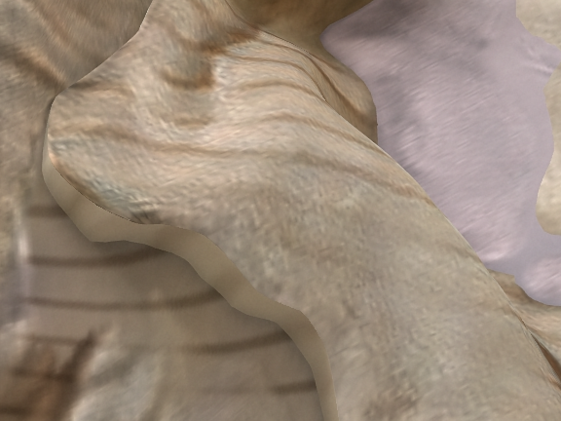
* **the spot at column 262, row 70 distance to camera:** 924 mm
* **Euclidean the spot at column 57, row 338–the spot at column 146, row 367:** 33 mm
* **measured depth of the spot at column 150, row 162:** 883 mm
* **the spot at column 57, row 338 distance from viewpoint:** 855 mm
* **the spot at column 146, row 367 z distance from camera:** 861 mm
